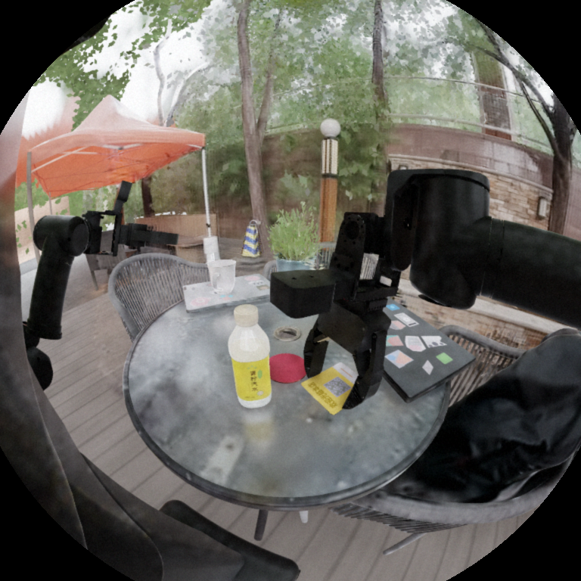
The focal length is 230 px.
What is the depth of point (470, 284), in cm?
15.2
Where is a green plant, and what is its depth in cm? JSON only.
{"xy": [281, 232], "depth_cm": 74.0}
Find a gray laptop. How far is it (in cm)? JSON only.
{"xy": [250, 293], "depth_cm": 70.3}
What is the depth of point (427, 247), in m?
0.17
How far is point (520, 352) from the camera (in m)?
0.39
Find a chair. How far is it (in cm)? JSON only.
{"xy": [128, 324], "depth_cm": 60.9}
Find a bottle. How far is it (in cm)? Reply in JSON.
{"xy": [250, 358], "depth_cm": 28.1}
